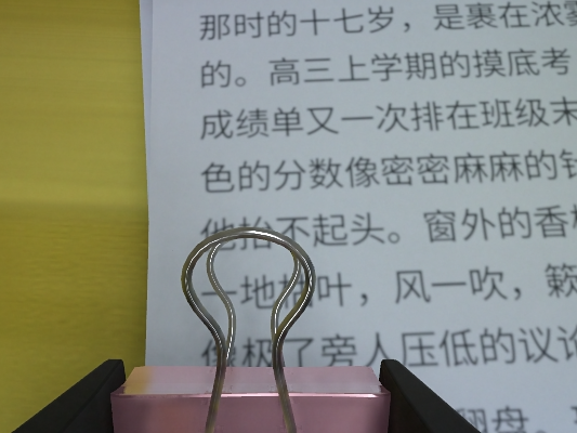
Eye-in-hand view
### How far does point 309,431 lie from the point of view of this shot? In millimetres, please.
104

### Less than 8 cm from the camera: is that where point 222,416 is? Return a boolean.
False

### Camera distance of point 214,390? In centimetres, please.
9.8

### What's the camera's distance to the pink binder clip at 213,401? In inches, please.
3.9

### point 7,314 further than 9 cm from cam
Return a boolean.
True

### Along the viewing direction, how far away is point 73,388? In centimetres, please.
9.3

